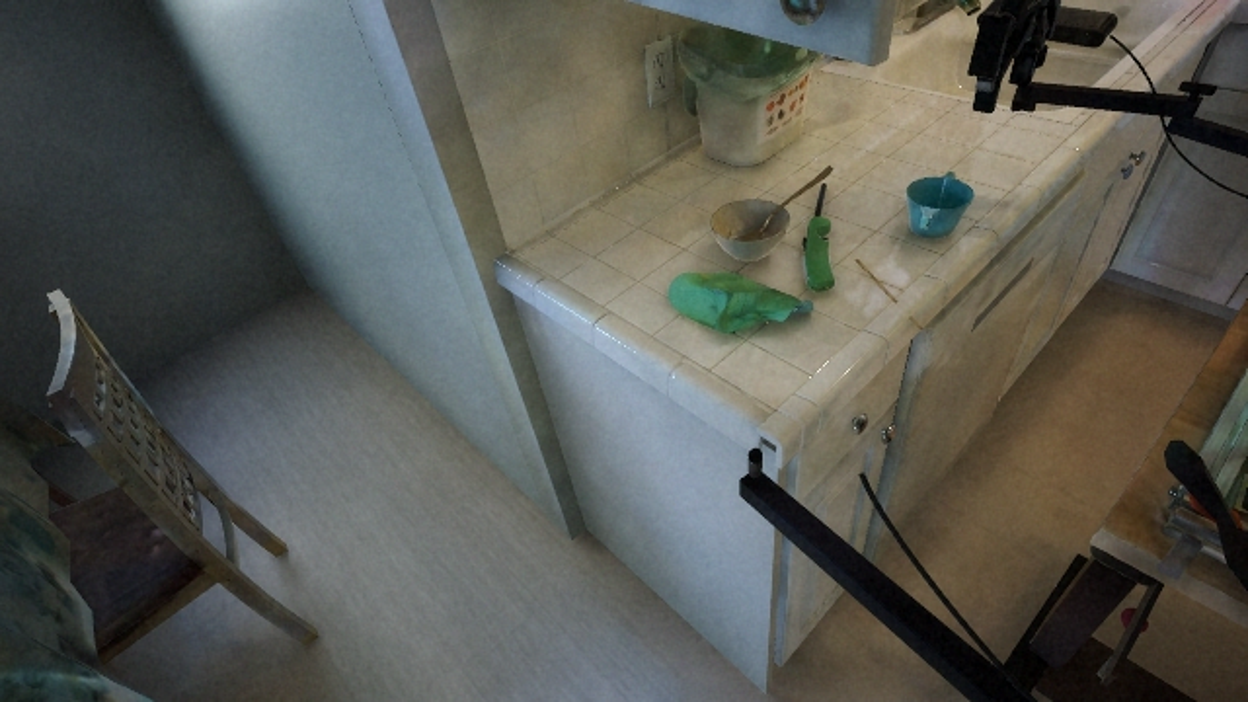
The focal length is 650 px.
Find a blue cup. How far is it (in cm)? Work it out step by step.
Position in the image: (936, 203)
Edge pixels: (907, 204), (970, 204)
Span in pixels = 970 - 907 = 63 px
Physical span ≈ 10.1 cm
Distance from the camera = focal length * physical span / span in pixels = 650 * 10.1 / 63 = 104.2 cm
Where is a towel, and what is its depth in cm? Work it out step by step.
Position in the image: (724, 293)
Edge pixels: (670, 303), (813, 303)
Span in pixels = 813 - 670 = 143 px
Physical span ≈ 21.0 cm
Distance from the camera = focal length * physical span / span in pixels = 650 * 21.0 / 143 = 95.5 cm
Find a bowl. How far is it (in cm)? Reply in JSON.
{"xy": [749, 219], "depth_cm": 109.5}
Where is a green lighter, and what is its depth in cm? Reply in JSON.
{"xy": [814, 244], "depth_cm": 103.8}
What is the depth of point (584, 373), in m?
1.180
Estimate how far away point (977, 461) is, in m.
1.785
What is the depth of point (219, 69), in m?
1.779
